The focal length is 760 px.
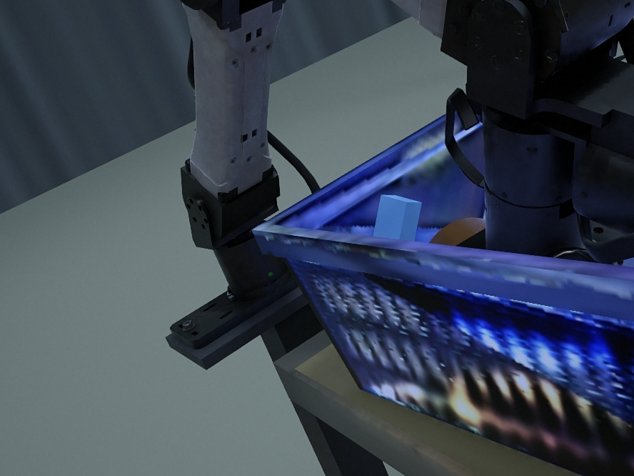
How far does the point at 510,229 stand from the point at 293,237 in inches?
5.76

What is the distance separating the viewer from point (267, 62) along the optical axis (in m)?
0.600

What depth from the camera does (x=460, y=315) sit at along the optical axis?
1.376ft

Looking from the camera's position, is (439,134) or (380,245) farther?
(439,134)

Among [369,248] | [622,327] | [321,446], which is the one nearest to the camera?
[622,327]

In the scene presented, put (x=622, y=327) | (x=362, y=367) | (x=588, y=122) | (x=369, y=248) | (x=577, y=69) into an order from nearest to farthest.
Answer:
(x=622, y=327), (x=588, y=122), (x=577, y=69), (x=369, y=248), (x=362, y=367)

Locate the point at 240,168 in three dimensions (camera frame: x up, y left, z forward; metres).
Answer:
(0.061, 0.066, 0.667)

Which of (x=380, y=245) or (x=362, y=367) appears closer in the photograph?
(x=380, y=245)

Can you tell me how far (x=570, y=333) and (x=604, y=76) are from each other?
0.126 meters

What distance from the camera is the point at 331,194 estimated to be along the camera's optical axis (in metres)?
0.567

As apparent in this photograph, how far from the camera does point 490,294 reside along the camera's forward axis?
0.375 metres

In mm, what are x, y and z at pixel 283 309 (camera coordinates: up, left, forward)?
(-69, 33, 741)

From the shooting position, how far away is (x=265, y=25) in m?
0.567

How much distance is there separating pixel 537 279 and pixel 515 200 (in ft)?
0.262

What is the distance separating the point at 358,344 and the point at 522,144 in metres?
0.209

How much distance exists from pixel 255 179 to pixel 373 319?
241 millimetres

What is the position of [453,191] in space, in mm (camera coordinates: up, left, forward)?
(38, -112, 628)

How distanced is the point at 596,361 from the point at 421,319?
0.120 metres

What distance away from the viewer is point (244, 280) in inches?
29.67

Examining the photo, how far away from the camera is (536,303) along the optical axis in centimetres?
35.2

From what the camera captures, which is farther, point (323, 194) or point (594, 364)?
point (323, 194)

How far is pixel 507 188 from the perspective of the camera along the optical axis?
411 millimetres

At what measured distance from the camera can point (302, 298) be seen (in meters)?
0.751
